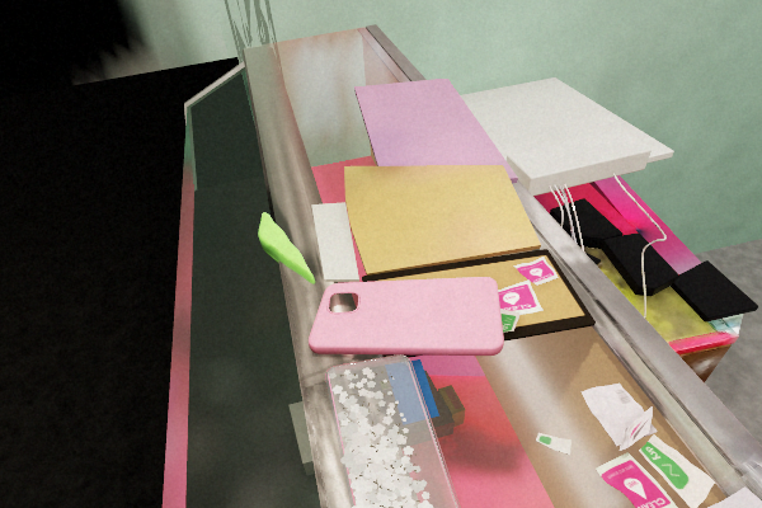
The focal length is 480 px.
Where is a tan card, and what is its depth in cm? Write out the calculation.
Pixel: (464, 216)
Endpoints: (349, 222), (518, 197)
Size in the image = √((518 − 349)² + (222 − 197)²) = 171 px
True size ≈ 18.1 cm
Distance = focal length × true size ÷ size in the image = 480 × 18.1 ÷ 171 = 50.8 cm
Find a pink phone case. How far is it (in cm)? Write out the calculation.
Pixel: (429, 307)
Endpoints: (316, 316), (501, 316)
Size in the image = 501 − 316 = 185 px
True size ≈ 15.3 cm
Distance = focal length × true size ÷ size in the image = 480 × 15.3 ÷ 185 = 39.7 cm
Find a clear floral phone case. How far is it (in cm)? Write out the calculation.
Pixel: (415, 492)
Endpoints: (343, 463), (439, 443)
Size in the image = √((439 − 343)² + (463 − 443)²) = 98 px
True size ≈ 6.5 cm
Distance = focal length × true size ÷ size in the image = 480 × 6.5 ÷ 98 = 31.8 cm
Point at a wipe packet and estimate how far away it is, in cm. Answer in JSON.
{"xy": [513, 296], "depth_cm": 41.8}
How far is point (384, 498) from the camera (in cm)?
29.9
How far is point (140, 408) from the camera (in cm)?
171.3
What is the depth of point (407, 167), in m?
0.56
